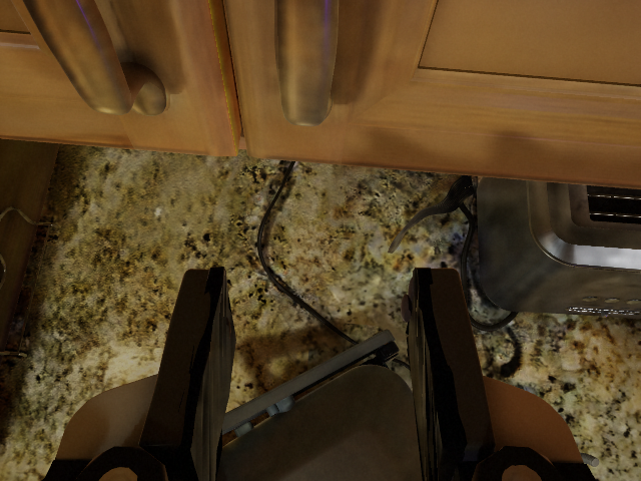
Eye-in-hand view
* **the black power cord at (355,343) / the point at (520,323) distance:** 0.202 meters
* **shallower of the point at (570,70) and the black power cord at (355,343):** the point at (570,70)
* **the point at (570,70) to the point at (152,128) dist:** 0.139 meters
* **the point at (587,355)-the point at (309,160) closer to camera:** the point at (309,160)
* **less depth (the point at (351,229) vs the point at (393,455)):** the point at (393,455)
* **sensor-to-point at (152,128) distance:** 0.215 meters
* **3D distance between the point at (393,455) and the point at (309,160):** 0.377 meters
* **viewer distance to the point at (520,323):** 0.737 meters
